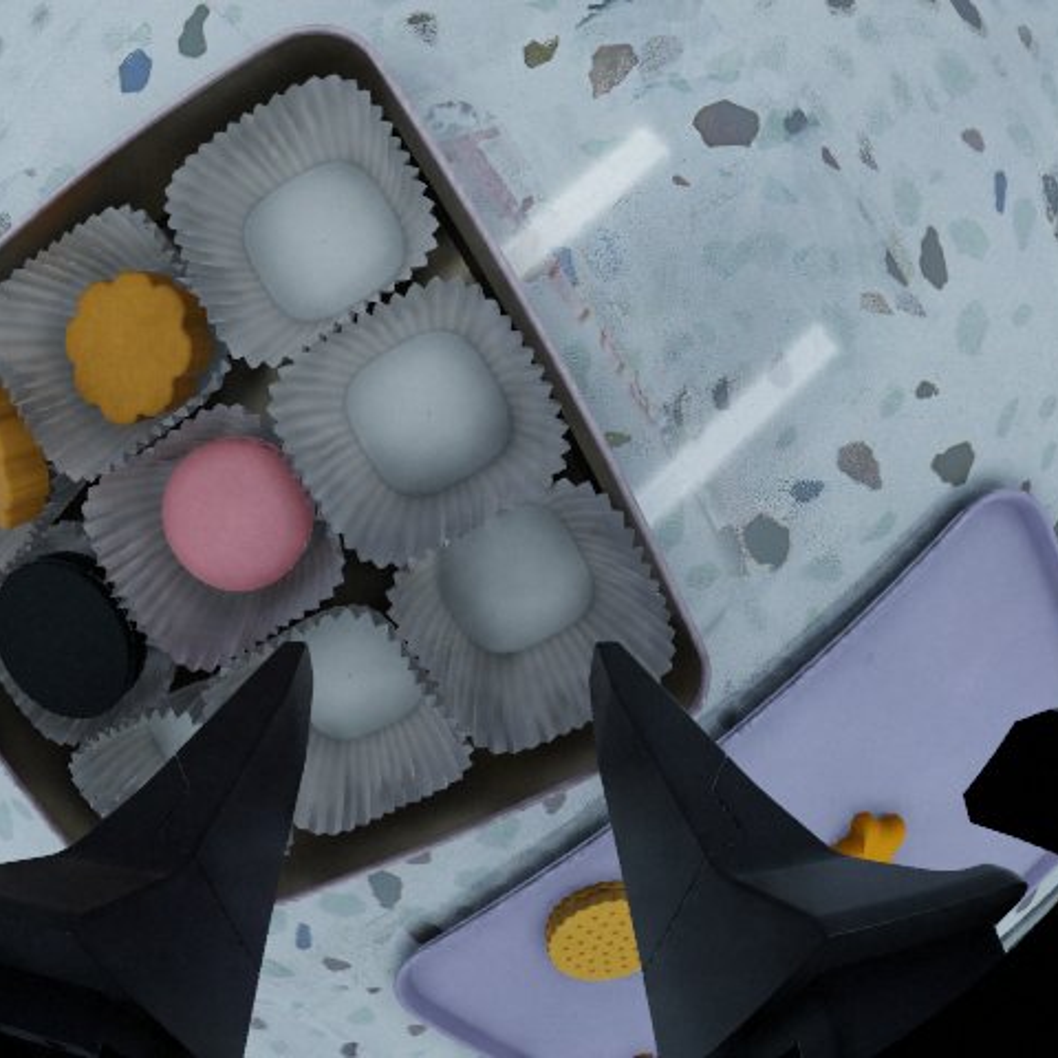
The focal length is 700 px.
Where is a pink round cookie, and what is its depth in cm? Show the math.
Location: (225, 527)
Opposite edges: (194, 451), (279, 579)
Size in the image = √((279 − 194)² + (579 − 451)²) = 154 px
Actual size ≈ 4.1 cm
Depth = focal length × actual size / size in the image = 700 × 4.1 / 154 = 18.6 cm
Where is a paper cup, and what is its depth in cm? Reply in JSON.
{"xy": [355, 435], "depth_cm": 18.9}
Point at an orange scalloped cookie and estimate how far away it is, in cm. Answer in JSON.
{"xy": [137, 325], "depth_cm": 16.4}
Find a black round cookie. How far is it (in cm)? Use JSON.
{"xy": [42, 600], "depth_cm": 16.3}
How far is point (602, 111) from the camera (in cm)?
16.9
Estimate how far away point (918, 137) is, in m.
0.166
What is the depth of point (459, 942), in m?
0.234
